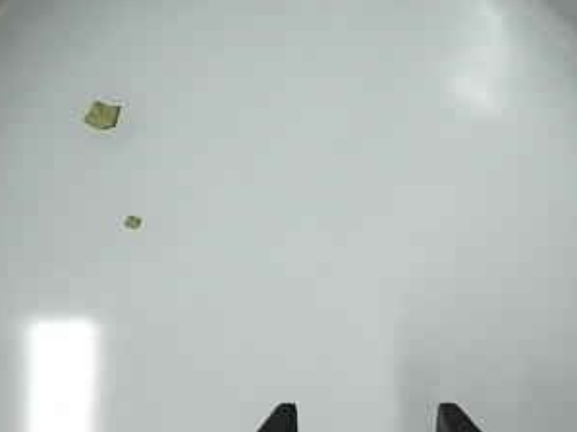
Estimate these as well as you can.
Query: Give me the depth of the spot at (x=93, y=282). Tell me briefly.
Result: 16.3 cm or so.
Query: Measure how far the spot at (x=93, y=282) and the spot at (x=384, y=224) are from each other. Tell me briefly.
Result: Approximately 7.7 cm.
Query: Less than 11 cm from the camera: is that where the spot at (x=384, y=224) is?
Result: no
